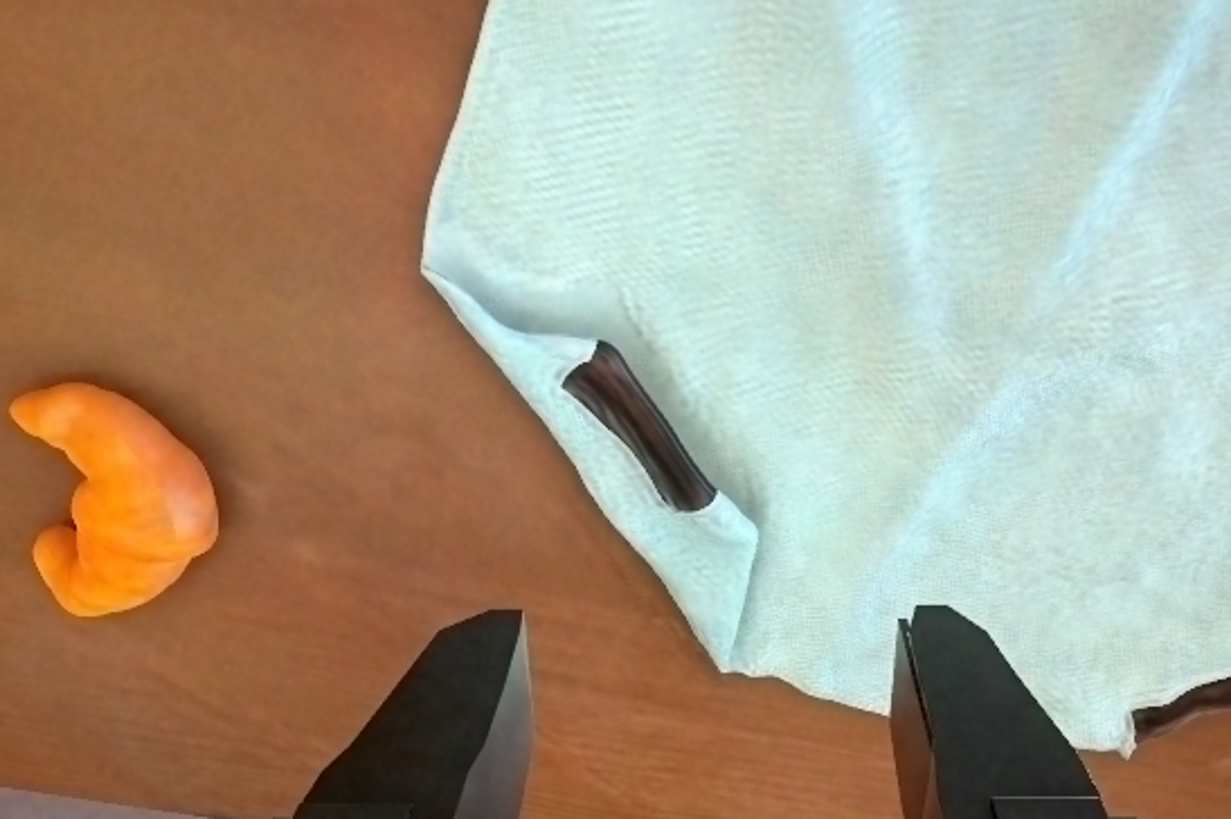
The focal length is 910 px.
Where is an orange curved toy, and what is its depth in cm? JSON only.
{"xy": [136, 500], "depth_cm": 22.3}
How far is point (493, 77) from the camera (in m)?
0.206
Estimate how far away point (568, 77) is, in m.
0.207
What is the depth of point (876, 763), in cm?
28.9
